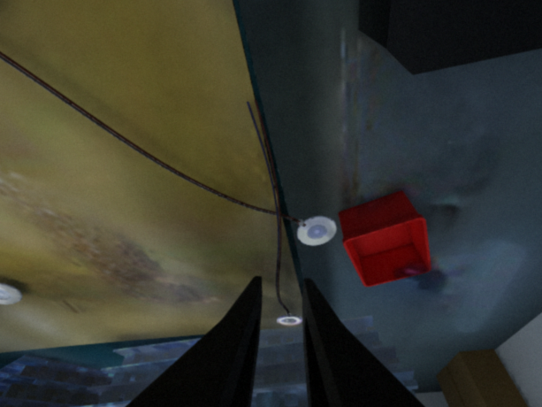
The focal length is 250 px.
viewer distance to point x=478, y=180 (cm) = 101
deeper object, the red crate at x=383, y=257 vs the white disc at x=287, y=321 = red crate
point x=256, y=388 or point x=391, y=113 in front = point x=256, y=388
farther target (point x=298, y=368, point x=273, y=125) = point x=273, y=125
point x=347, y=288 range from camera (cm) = 162
